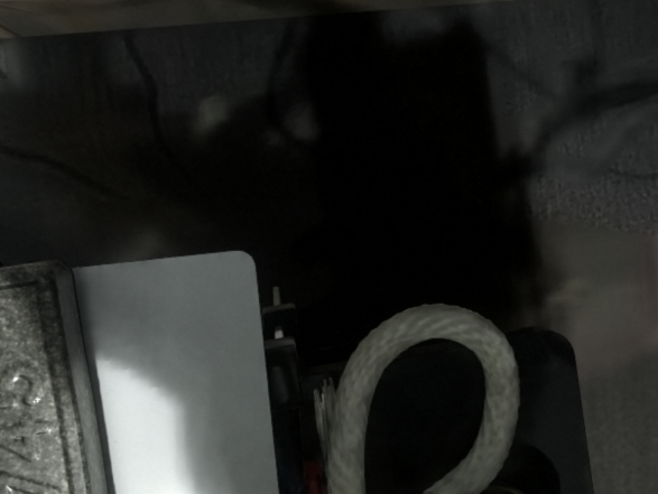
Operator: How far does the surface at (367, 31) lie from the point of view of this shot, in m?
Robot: 1.25
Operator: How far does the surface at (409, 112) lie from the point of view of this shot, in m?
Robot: 1.27
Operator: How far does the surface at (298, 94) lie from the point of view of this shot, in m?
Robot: 1.25
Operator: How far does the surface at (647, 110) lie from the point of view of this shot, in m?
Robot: 1.30
